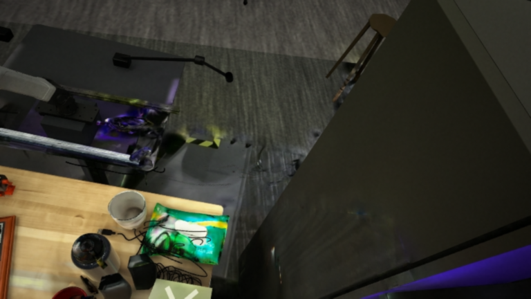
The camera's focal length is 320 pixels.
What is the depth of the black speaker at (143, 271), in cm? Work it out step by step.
Actual span ~ 7.0 cm
Endpoints: (131, 276), (156, 266)
Span in pixels = sqrt((156 - 131)**2 + (276 - 266)**2) = 27 px
Depth = focal length * actual span / span in pixels = 320 * 7.0 / 27 = 83.0 cm
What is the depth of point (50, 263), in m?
0.914
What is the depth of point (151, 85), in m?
1.504
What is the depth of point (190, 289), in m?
0.818
